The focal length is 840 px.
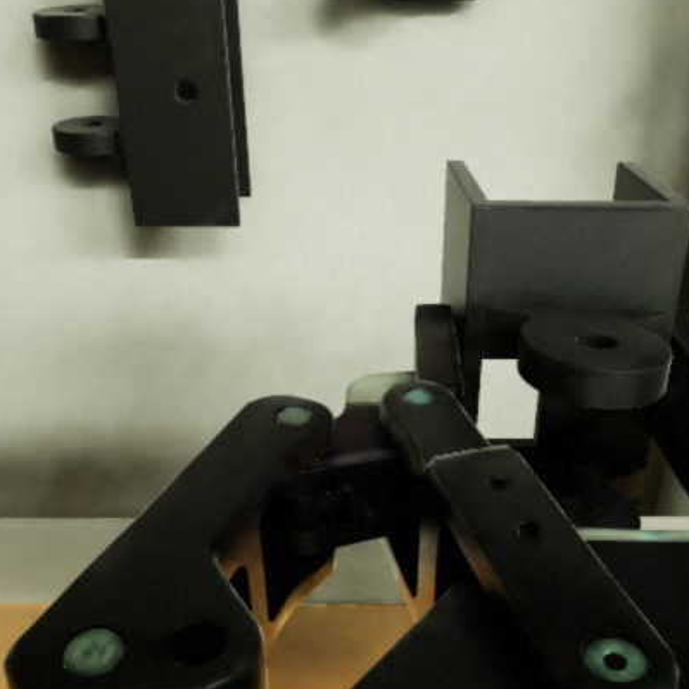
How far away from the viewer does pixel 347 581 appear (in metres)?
0.208

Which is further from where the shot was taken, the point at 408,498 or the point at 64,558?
the point at 64,558

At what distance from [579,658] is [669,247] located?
0.089m

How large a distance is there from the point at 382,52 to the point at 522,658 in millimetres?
220

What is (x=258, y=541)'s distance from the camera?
0.341 ft

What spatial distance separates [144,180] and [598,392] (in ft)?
0.534

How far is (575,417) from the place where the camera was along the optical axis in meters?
0.155

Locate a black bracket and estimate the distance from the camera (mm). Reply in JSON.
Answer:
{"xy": [187, 56], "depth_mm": 230}

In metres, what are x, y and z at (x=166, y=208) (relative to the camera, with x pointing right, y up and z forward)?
(-0.051, 0.039, 0.249)

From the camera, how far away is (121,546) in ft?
0.304

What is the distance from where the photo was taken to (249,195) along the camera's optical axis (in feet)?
0.916

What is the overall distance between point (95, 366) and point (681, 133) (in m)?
0.217

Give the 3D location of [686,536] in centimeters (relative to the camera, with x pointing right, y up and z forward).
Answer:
(4.1, -2.3, 9.7)

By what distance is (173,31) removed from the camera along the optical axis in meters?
0.228

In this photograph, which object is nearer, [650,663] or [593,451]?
[650,663]

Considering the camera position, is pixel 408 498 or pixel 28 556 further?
pixel 28 556

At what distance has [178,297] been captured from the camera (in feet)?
0.974

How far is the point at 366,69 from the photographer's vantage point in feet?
0.868
